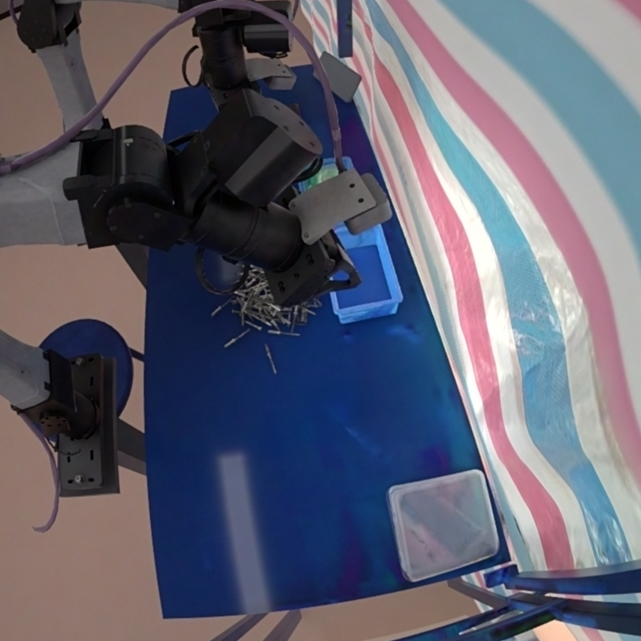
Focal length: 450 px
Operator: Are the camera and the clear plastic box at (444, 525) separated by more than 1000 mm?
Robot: no
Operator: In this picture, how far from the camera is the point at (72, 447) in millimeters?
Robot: 558
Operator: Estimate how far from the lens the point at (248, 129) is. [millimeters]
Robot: 268
